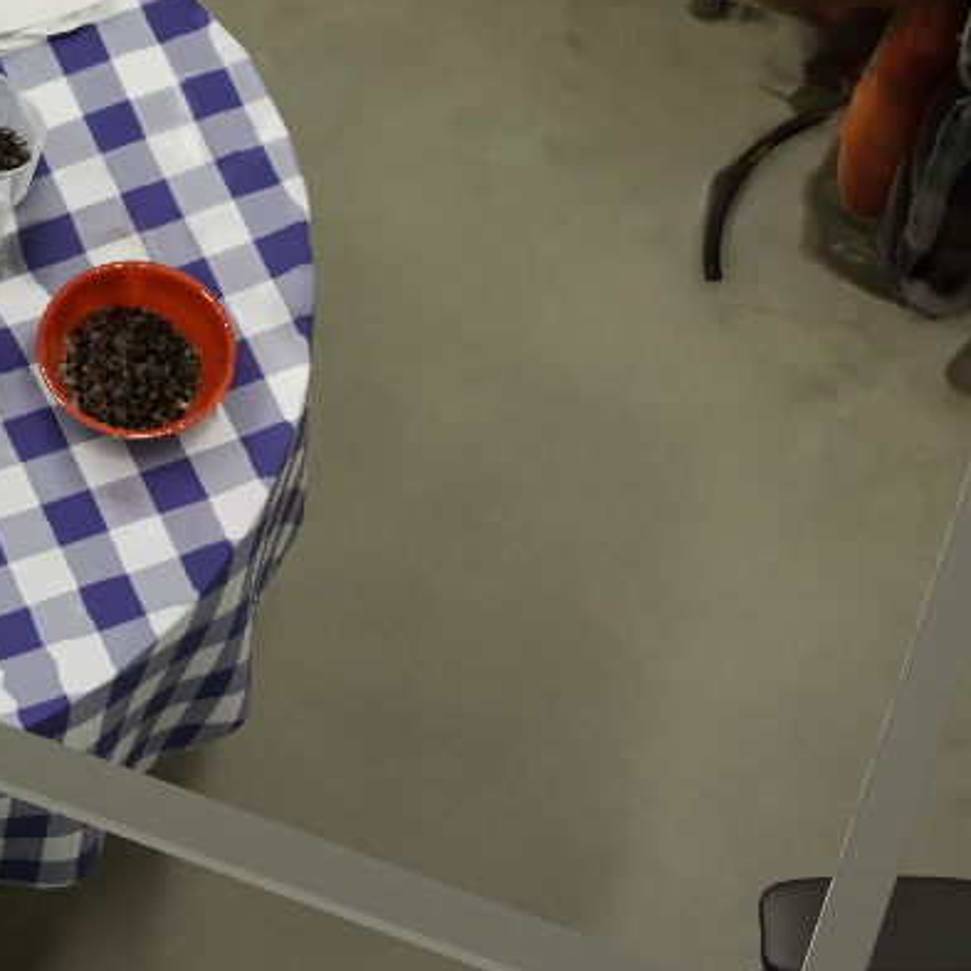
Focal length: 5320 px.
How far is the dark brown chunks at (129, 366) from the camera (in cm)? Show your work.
True span ~ 11.7 cm
Edge pixels: (59, 366), (199, 366)
Span in the image = 199 - 59 = 140 px
Depth = focal length * true span / span in the image = 5320 * 11.7 / 140 = 444.6 cm
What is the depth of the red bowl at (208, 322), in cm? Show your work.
True span ~ 16.5 cm
Edge pixels: (37, 349), (237, 349)
Span in the image = 237 - 37 = 200 px
Depth = focal length * true span / span in the image = 5320 * 16.5 / 200 = 438.9 cm
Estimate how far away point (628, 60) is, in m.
5.478
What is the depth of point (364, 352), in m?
5.295
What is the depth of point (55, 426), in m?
4.402
